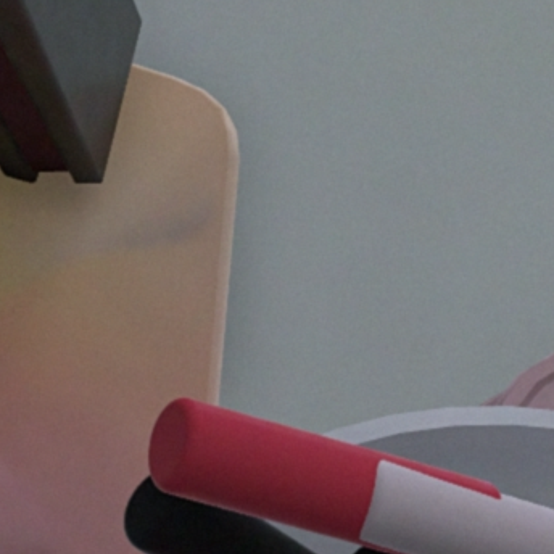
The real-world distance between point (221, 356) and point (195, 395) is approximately 0.009 metres.
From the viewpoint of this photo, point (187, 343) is 0.589 metres away.
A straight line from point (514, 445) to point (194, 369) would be 0.134 metres long.
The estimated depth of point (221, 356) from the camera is 0.592 metres.
